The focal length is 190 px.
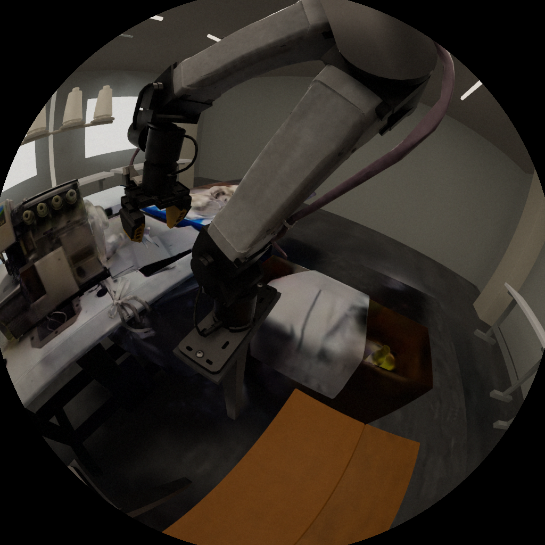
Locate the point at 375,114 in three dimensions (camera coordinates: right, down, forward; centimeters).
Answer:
(6.5, -9.9, 8.2)

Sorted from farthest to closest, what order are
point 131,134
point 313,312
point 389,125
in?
point 313,312
point 131,134
point 389,125

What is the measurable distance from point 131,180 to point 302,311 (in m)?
0.576

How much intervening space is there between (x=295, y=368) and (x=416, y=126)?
0.627m

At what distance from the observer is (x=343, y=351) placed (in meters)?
0.508

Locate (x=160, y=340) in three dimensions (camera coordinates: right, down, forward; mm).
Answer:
(-253, 154, 371)

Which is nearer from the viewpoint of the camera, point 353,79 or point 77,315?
point 353,79

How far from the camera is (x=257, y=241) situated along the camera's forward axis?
18.9 cm

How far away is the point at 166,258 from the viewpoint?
428 millimetres

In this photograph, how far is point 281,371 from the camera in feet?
1.952

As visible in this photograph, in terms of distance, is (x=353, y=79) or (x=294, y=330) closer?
(x=353, y=79)

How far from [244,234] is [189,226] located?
18.65 inches

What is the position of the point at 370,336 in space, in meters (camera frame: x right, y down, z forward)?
(0.466, 0.306, 0.815)

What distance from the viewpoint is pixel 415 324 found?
2.182 ft

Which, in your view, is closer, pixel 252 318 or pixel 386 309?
pixel 252 318

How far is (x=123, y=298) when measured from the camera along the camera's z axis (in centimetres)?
30.4

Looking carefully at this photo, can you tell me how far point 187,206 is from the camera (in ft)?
1.047

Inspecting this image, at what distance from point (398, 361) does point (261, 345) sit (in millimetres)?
656

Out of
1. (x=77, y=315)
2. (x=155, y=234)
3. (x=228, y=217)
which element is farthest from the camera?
(x=155, y=234)

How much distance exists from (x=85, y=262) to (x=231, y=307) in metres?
0.364

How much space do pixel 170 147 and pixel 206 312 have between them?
1.521ft

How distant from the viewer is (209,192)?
2.911ft

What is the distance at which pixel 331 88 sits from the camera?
0.082 metres
